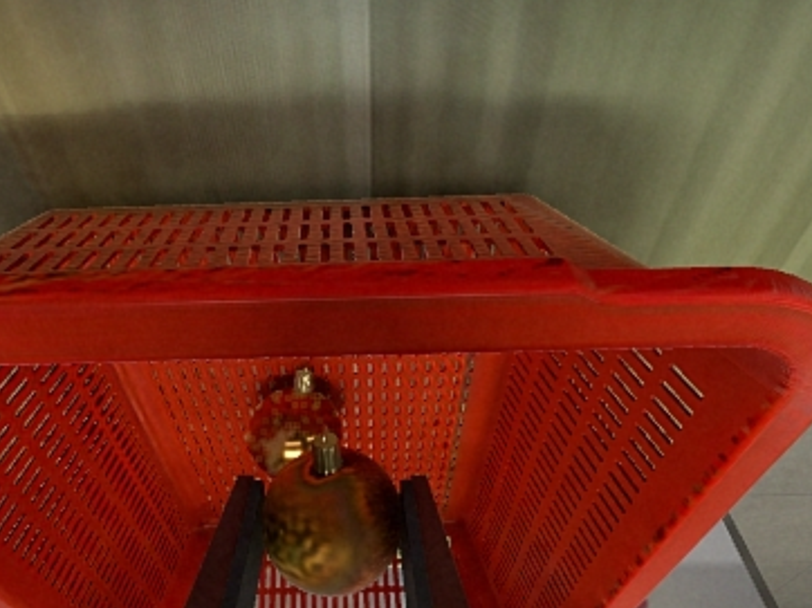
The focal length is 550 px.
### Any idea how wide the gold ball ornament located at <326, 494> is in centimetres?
3.7 centimeters

